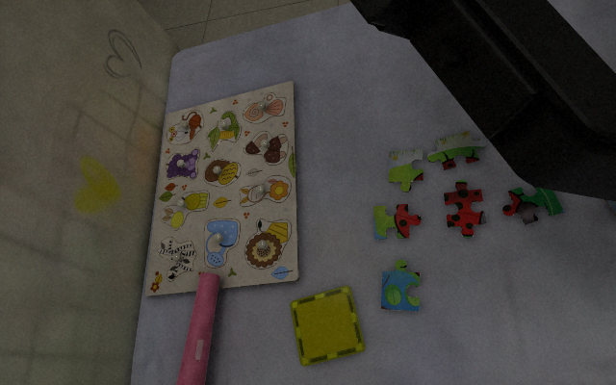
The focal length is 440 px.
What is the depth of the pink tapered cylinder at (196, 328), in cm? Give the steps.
True size ≈ 2.7 cm
Endpoints: (188, 327), (211, 332)
Size in the image = √((211 − 188)² + (332 − 327)²) = 24 px
Depth = focal length × true size / size in the image = 440 × 2.7 / 24 = 49.5 cm
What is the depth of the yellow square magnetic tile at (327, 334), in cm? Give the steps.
True size ≈ 7.3 cm
Endpoints: (317, 293), (333, 358)
Size in the image = √((333 − 317)² + (358 − 293)²) = 67 px
Depth = focal length × true size / size in the image = 440 × 7.3 / 67 = 47.9 cm
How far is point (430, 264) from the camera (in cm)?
48.2
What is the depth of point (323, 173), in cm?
57.1
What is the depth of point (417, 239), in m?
0.498
